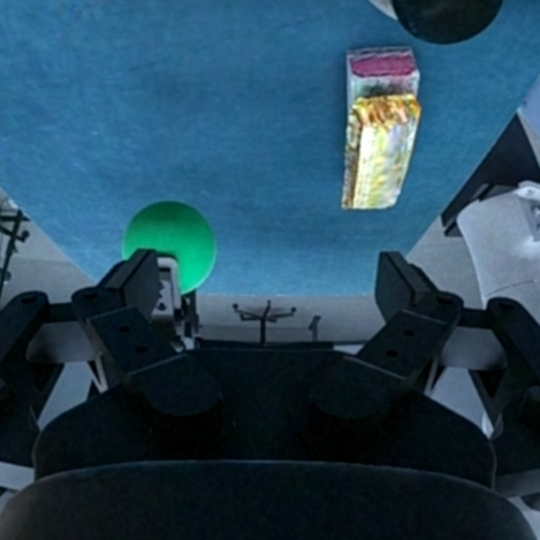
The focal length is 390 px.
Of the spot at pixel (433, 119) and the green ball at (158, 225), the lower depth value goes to the green ball at (158, 225).
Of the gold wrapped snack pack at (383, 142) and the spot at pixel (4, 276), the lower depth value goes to the gold wrapped snack pack at (383, 142).
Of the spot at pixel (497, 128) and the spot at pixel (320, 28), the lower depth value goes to the spot at pixel (320, 28).
